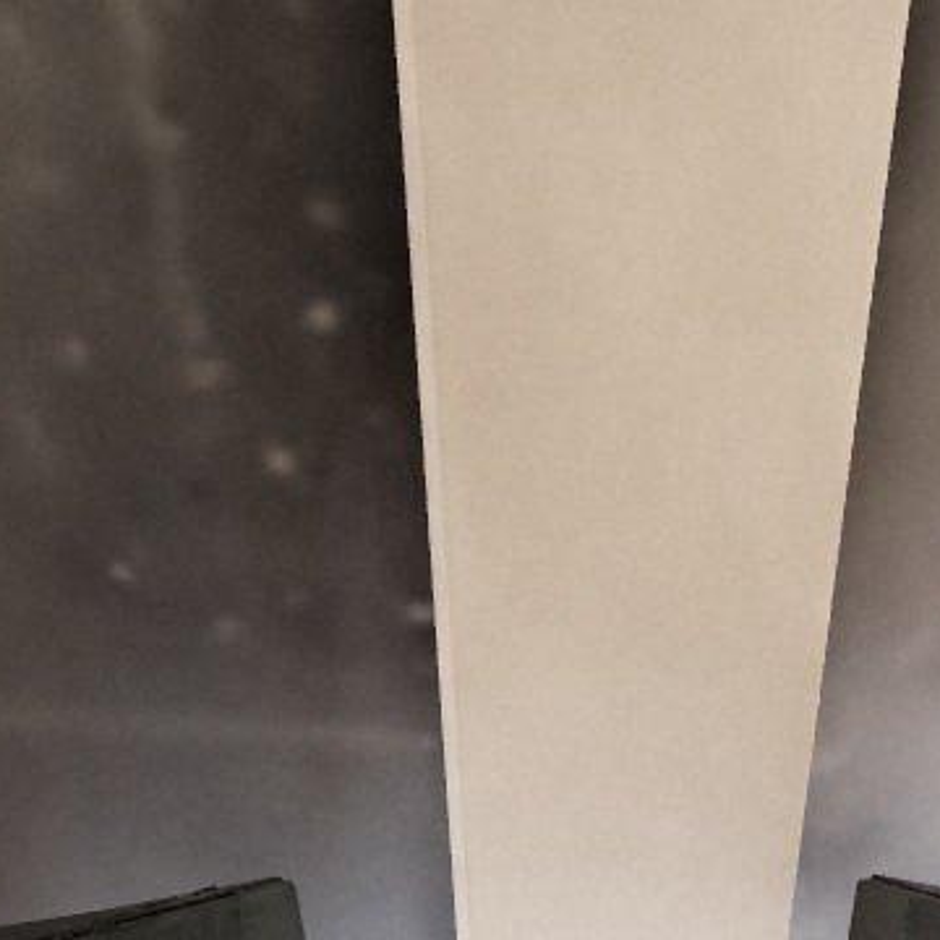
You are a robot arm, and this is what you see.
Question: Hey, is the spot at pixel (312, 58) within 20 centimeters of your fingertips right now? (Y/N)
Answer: Y

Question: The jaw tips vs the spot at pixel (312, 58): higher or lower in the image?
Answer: lower

